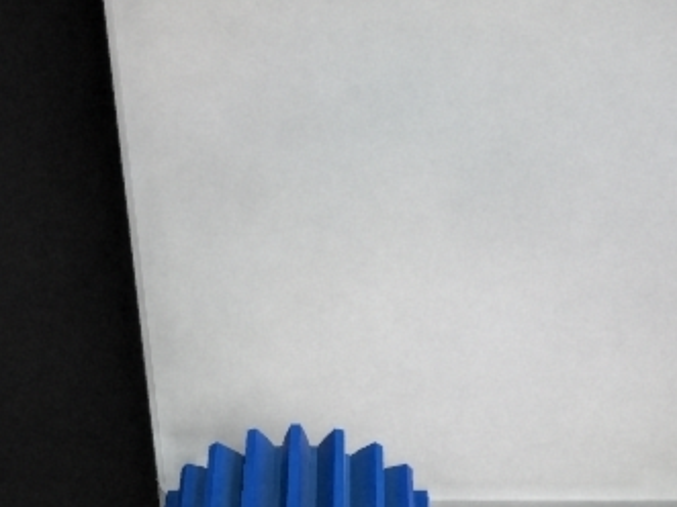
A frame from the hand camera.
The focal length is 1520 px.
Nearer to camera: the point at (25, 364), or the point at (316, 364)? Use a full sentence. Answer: Of the point at (25, 364) and the point at (316, 364), the lower depth value goes to the point at (316, 364).
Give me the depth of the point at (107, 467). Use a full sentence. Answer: Measured from the camera, the point at (107, 467) is 18.0 cm away.
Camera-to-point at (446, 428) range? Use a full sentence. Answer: The depth of the point at (446, 428) is 14.7 cm.
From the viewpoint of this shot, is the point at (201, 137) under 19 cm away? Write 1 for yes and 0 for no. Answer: 1
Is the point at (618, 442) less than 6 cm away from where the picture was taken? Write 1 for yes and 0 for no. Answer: 0
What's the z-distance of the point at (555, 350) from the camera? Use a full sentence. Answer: By my estimate, the point at (555, 350) is 14.1 cm from the camera.
